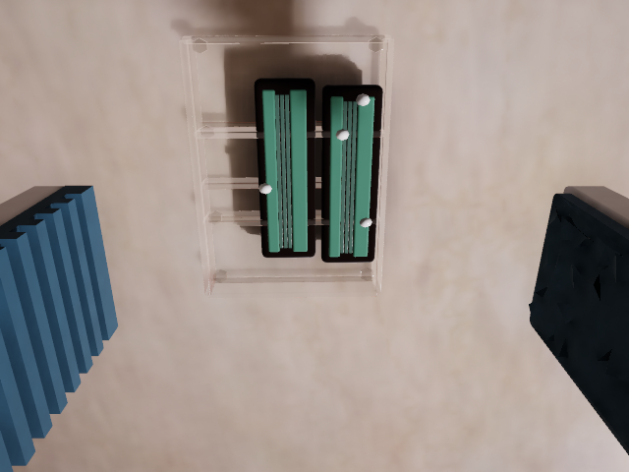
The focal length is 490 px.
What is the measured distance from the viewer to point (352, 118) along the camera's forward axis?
10.2cm

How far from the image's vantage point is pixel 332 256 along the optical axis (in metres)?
0.113

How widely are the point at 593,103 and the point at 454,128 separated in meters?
0.031

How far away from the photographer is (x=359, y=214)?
109 millimetres

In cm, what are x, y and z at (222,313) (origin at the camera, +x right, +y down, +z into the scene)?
(-2.4, 2.0, 12.8)

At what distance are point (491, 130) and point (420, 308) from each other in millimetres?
48

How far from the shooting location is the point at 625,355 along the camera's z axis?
5.5cm

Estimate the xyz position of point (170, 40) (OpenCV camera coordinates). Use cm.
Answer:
(-3.0, -4.1, 10.3)

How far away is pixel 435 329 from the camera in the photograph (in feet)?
0.429

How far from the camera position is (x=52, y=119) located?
4.27 inches

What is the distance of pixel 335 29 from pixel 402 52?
1.5 cm

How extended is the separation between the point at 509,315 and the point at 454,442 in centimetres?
4.5

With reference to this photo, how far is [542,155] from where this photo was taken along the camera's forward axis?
113 mm

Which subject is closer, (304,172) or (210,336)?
(304,172)

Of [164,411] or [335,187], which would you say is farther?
[164,411]

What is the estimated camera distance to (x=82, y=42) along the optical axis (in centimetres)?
10.3
